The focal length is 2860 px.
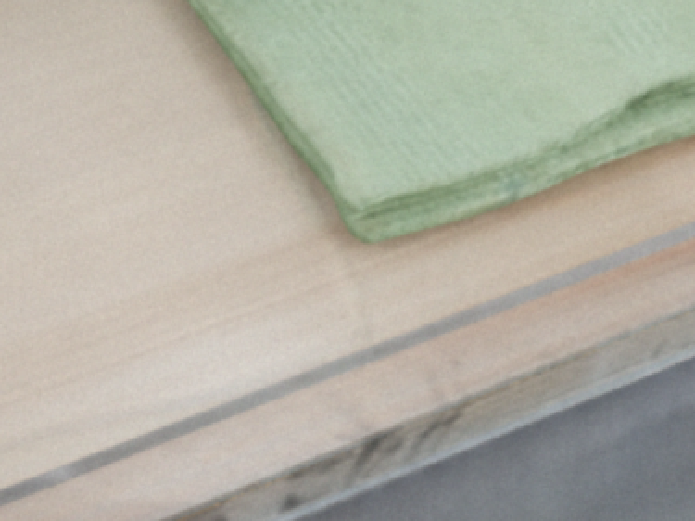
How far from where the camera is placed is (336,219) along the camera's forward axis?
20.26 inches

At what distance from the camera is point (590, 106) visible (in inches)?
20.59

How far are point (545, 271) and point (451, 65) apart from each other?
48 millimetres

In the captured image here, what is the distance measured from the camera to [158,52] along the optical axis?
1.788ft

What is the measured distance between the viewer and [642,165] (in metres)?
0.523

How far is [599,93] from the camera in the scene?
1.723 feet

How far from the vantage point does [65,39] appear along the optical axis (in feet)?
1.797

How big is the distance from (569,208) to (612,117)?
0.82 inches

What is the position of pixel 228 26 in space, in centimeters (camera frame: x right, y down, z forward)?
(-2.2, -4.4, 53.9)

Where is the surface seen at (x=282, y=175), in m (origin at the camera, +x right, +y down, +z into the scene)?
(-0.012, -0.016, 0.522)

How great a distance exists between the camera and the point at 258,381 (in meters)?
0.489

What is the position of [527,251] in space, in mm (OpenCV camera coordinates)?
(32, -2, 509)

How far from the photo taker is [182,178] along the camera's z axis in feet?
1.712

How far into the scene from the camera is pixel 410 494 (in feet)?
1.760
